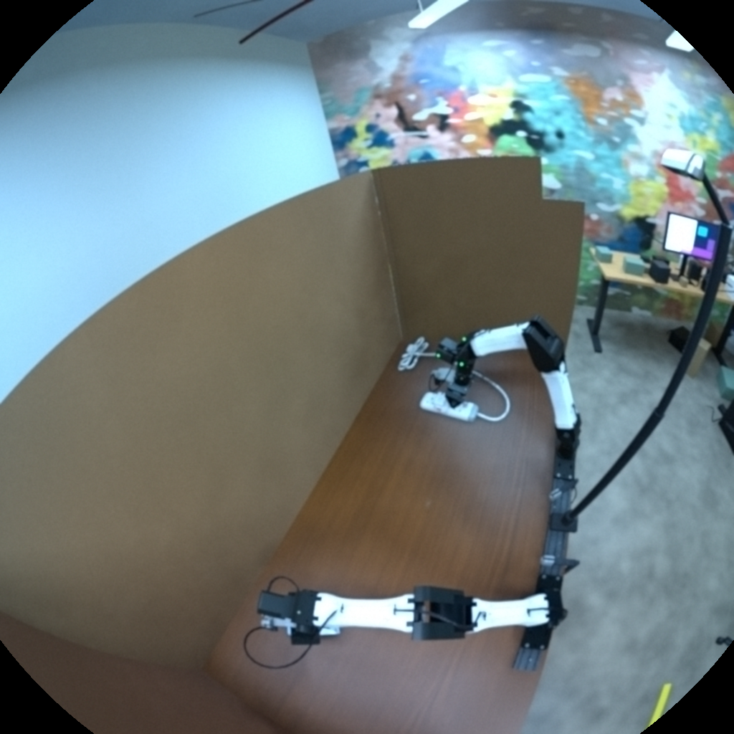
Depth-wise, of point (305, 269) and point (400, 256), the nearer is point (305, 269).
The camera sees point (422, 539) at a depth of 78 cm.
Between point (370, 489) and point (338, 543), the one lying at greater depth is point (370, 489).
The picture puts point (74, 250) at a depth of 93 cm.
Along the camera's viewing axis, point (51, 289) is 87 cm out.
